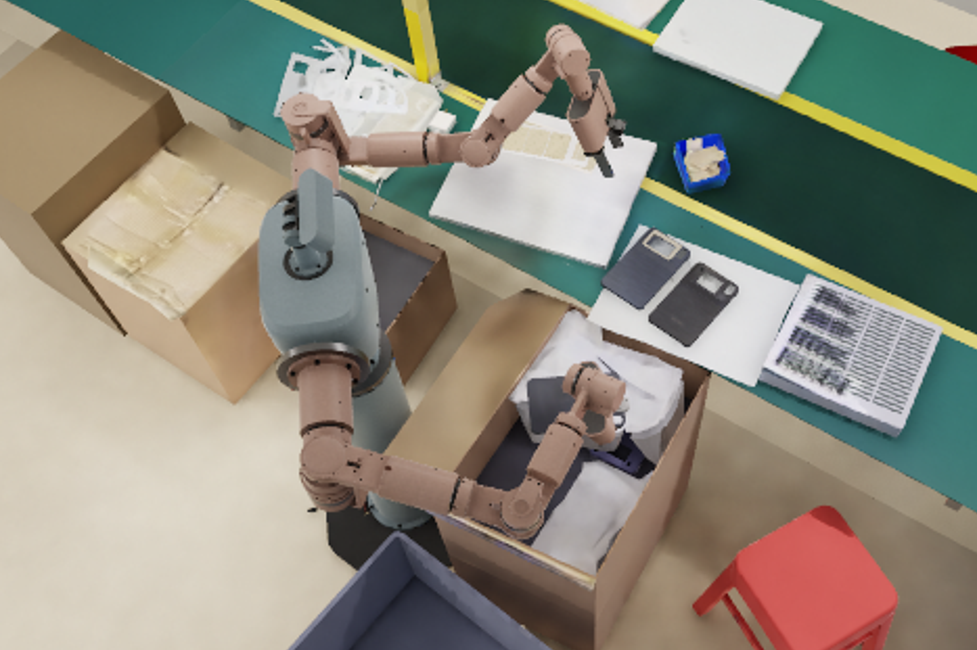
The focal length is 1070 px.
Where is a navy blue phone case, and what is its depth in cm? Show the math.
Position in the image: (632, 270)
Edges: (627, 252), (664, 286)
Apparent size = sqrt((664 - 627)**2 + (286 - 252)**2) = 50 px
True size ~ 12.3 cm
Depth = focal length * true size / apparent size = 1070 * 12.3 / 50 = 263.2 cm
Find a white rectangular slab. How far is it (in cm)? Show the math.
Position in the image: (708, 15)
Edges: (675, 13), (800, 62)
Apparent size = sqrt((800 - 675)**2 + (62 - 13)**2) = 134 px
True size ~ 36.3 cm
Depth = focal length * true size / apparent size = 1070 * 36.3 / 134 = 289.9 cm
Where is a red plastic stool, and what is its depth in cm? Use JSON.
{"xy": [812, 582], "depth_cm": 243.2}
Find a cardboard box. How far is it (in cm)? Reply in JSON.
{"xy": [170, 239], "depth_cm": 287.9}
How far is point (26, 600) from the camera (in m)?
2.887
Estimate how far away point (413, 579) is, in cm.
263.6
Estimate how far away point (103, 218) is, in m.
2.890
